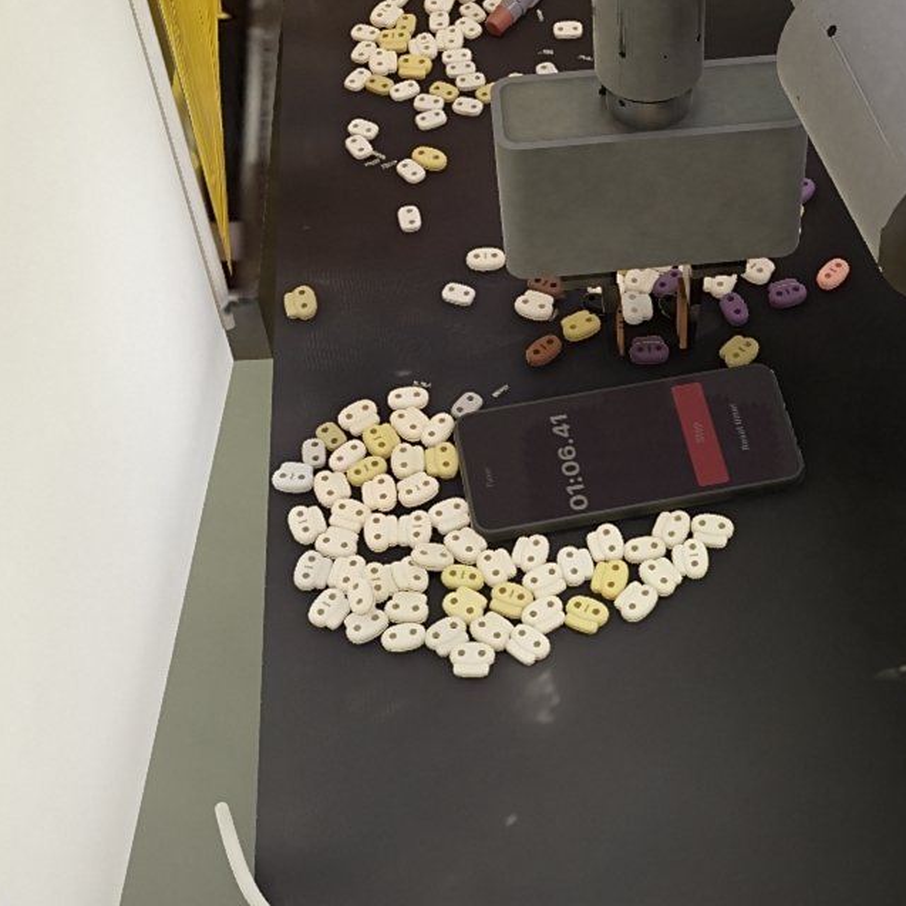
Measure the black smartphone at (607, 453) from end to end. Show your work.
Physical size ≈ 16.3 cm
Endpoints: (462, 480), (790, 421)
Apparent size = √((790 − 462)² + (480 − 421)²) = 333 px
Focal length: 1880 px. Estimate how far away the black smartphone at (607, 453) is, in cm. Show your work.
Distance = focal length × physical size ÷ apparent size = 1880 × 16.3 ÷ 333 = 92.0 cm
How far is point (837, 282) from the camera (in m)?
0.984
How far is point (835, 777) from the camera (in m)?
0.816
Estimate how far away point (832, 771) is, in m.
0.818
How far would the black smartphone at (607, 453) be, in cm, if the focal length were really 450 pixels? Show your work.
Distance = focal length × physical size ÷ apparent size = 450 × 16.3 ÷ 333 = 22.0 cm
